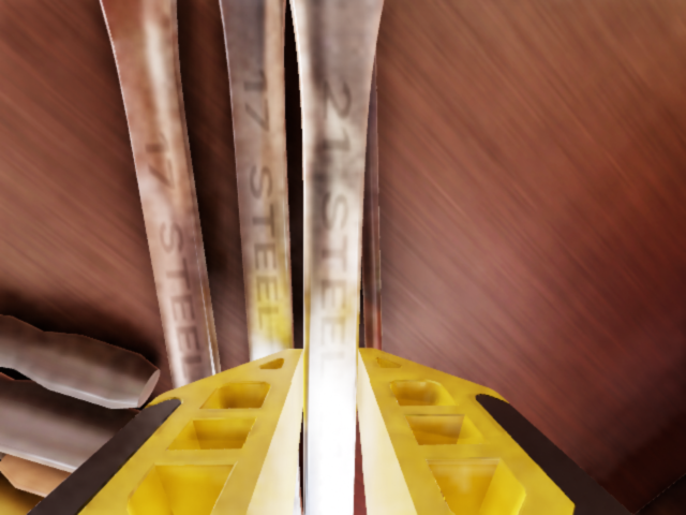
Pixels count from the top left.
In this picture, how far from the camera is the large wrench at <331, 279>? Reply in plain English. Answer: From where the picture was taken, the large wrench at <331, 279> is about 8.0 centimeters away.
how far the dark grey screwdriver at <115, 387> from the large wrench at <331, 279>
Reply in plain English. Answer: The actual distance between the dark grey screwdriver at <115, 387> and the large wrench at <331, 279> is close to 6.9 centimeters.
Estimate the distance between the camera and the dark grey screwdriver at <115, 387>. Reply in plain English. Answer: Along the camera's viewing axis, the dark grey screwdriver at <115, 387> is 8.9 centimeters out.
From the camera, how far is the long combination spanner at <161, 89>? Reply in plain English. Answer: From where the picture was taken, the long combination spanner at <161, 89> is about 7.9 centimeters away.
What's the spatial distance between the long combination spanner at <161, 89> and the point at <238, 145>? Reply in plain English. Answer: The straight-line distance between the long combination spanner at <161, 89> and the point at <238, 145> is 2.2 centimeters.
